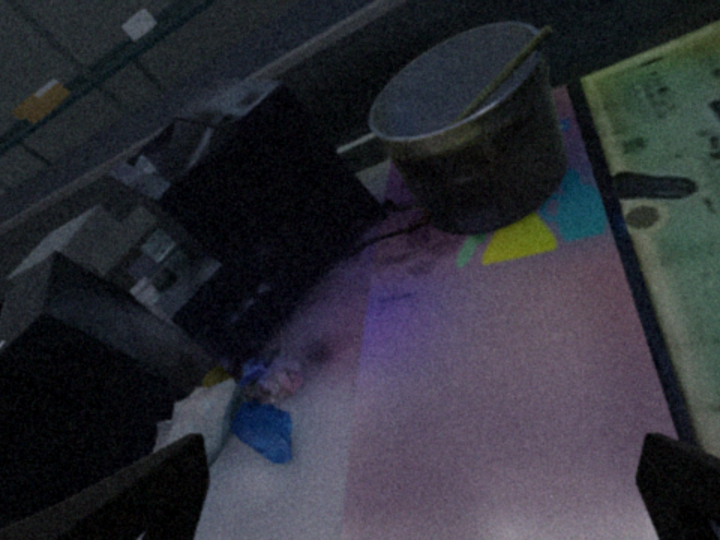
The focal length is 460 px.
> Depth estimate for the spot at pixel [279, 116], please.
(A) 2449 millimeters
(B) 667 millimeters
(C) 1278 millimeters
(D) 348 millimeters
D
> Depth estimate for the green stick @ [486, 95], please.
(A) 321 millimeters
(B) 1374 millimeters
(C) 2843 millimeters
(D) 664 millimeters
A
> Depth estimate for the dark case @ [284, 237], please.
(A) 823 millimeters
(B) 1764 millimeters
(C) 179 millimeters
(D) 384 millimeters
D
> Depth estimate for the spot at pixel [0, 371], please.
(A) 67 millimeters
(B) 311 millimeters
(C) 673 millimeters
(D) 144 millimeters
B
